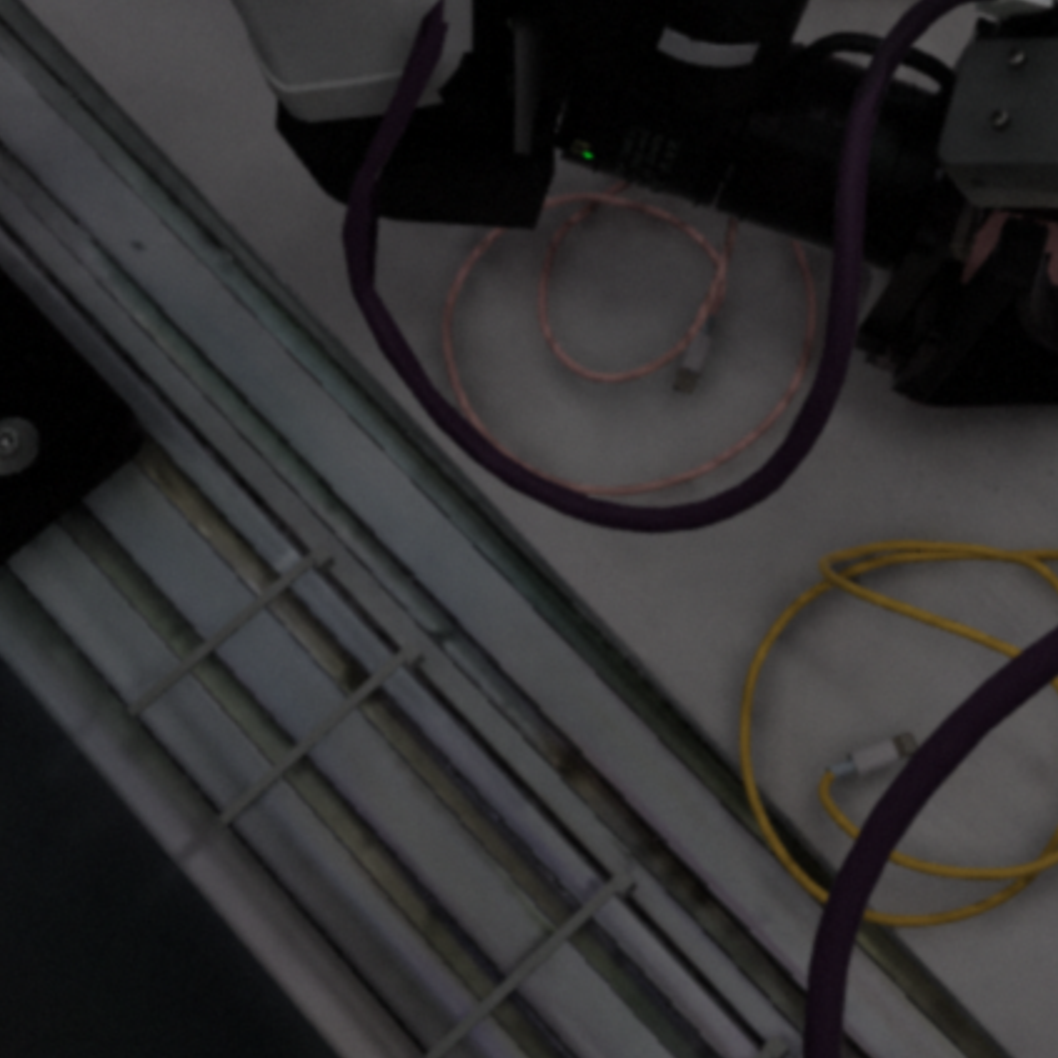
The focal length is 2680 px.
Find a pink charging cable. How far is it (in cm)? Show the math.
Pixel: (691, 356)
Endpoints: (543, 268), (722, 303)
Size in pixels = √((722 - 543)² + (303 - 268)²) = 182 px
True size ≈ 6.2 cm
Distance from the camera = focal length × true size / size in pixels = 2680 × 6.2 / 182 = 91.3 cm
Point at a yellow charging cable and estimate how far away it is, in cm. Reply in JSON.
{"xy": [969, 549], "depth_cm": 84.3}
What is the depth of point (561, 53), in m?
0.750
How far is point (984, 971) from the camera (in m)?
0.783
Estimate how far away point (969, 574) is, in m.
0.843
